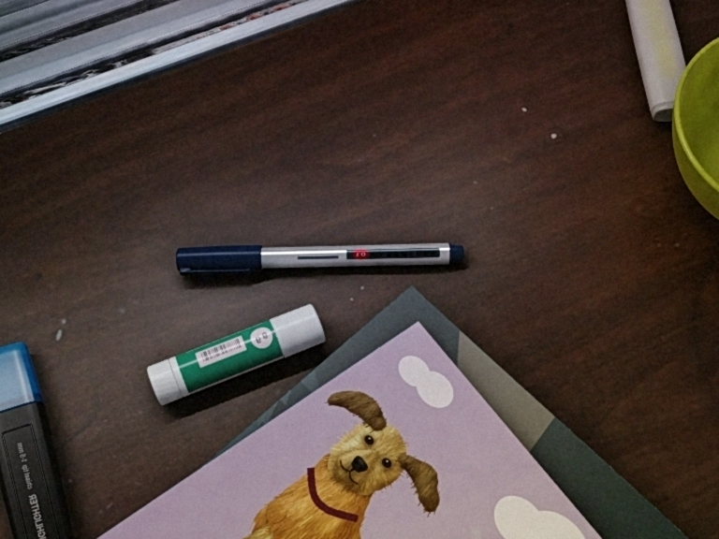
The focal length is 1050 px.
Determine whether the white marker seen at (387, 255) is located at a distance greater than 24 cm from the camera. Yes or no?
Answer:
Yes.
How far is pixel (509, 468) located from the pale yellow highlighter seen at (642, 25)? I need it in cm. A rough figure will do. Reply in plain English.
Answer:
distance from pixel (509, 468) to the pale yellow highlighter seen at (642, 25) is roughly 27 cm
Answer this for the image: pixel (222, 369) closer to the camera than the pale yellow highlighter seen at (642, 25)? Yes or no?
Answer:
Yes.
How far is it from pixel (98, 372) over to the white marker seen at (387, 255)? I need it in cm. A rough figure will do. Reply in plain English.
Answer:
As the crow flies, pixel (98, 372) to the white marker seen at (387, 255) is 15 cm.
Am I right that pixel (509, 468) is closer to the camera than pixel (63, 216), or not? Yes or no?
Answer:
Yes.
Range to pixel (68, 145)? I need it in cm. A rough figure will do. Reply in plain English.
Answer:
Measured from the camera, pixel (68, 145) is 56 cm away.
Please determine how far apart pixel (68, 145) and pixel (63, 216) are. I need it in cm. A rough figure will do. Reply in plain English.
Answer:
The real-world distance between pixel (68, 145) and pixel (63, 216) is approximately 4 cm.
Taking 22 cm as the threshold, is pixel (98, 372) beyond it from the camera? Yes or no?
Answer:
Yes.
